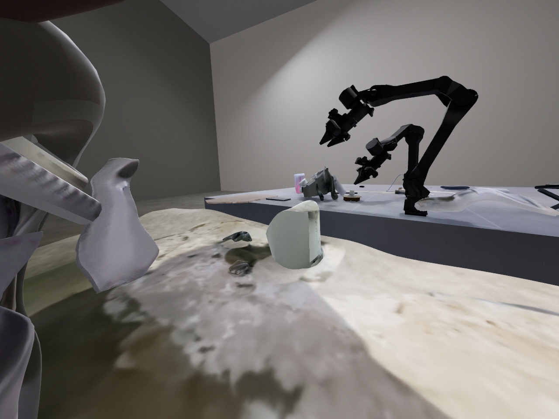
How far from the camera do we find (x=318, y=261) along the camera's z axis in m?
0.589

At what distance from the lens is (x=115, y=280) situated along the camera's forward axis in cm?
17.5

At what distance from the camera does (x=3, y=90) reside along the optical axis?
0.317 ft

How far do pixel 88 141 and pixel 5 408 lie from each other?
0.249 m

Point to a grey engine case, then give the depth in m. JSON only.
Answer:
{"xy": [322, 176], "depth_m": 0.924}

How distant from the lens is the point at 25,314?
23.7 centimetres

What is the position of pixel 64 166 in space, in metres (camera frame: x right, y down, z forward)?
(-0.222, -0.044, 0.181)

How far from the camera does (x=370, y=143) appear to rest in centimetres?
85.4

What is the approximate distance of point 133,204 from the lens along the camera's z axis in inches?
9.62

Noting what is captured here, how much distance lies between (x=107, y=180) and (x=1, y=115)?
15.4 centimetres

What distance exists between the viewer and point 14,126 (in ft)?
0.359

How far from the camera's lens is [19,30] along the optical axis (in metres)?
0.103

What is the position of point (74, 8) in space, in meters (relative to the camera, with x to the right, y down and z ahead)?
(-0.142, -0.140, 0.121)

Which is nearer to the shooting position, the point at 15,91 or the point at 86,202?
the point at 15,91

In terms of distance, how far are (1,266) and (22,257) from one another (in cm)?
1.2

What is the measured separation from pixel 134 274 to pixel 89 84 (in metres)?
0.185

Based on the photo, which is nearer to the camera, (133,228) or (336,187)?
(133,228)

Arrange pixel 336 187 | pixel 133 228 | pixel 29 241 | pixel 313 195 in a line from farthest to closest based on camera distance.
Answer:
pixel 336 187, pixel 313 195, pixel 133 228, pixel 29 241
